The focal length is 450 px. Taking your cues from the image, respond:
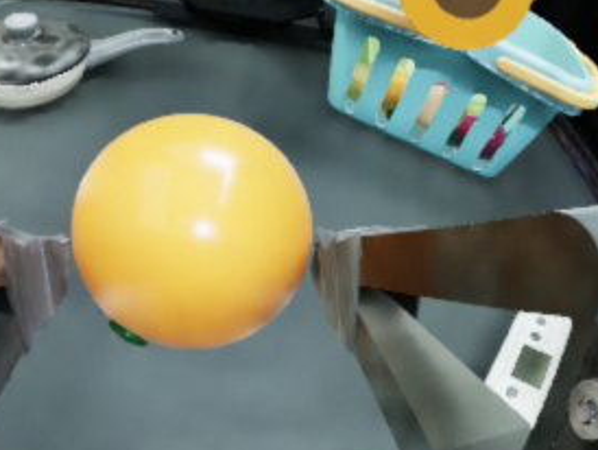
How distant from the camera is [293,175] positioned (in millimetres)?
99

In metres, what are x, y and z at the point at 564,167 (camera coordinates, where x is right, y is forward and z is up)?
(0.315, 0.471, 0.054)

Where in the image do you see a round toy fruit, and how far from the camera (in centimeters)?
[195,191], 8.1 centimeters

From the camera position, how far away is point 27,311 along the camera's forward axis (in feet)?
0.246

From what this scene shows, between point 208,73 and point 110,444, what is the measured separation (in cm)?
32.8

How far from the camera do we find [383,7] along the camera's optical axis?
0.943 ft

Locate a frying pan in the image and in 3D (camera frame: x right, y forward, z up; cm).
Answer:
(103, 49), at (-16.2, 33.3, 14.6)

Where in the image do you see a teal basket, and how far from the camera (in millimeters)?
[527, 57], 283 millimeters

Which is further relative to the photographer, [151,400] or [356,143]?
[356,143]

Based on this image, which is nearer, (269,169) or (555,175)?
(269,169)

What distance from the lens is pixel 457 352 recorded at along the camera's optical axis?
270 mm

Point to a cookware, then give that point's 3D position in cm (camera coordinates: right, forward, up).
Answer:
(20, 53), at (-20.8, 27.6, 12.6)

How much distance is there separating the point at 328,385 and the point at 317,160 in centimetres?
18.1

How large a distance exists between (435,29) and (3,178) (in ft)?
0.893

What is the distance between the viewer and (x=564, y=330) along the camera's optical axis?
258 mm

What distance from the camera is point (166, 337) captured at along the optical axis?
0.295 feet

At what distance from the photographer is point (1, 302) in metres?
0.074

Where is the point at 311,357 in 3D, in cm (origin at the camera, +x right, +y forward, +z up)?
(0.8, 24.4, -7.3)

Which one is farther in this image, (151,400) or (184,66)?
(184,66)

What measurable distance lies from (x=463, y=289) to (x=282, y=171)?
0.172ft

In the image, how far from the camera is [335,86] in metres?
0.383
